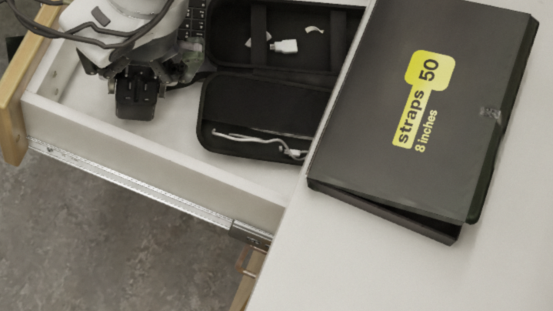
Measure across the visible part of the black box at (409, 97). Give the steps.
True size ≈ 17.0 cm
Endpoints: (346, 73), (504, 135)
Size in the image = √((504 − 346)² + (135 − 73)²) = 170 px
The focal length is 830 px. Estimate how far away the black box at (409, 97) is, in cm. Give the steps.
Distance = focal length × true size ÷ size in the image = 830 × 17.0 ÷ 170 = 83.0 cm
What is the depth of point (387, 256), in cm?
82.6
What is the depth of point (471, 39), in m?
0.86
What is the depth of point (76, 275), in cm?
169.5
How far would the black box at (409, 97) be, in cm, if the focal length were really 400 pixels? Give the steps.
Distance = focal length × true size ÷ size in the image = 400 × 17.0 ÷ 170 = 40.0 cm
